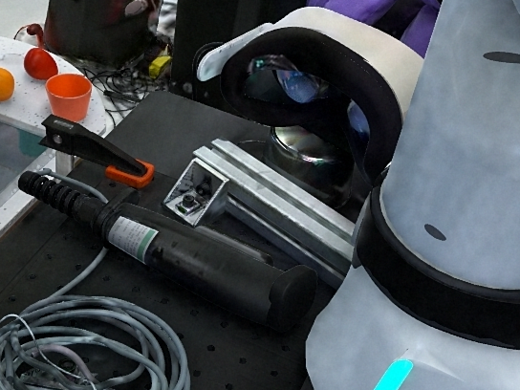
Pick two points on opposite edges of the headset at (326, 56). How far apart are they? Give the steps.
Real span ≈ 11.0 cm
Opposite edges: (287, 127), (348, 17)
Apparent span = √((348 − 287)² + (127 − 17)²) = 126 px
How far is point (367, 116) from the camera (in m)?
0.60
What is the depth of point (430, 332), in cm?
40.4
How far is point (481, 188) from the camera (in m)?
0.34
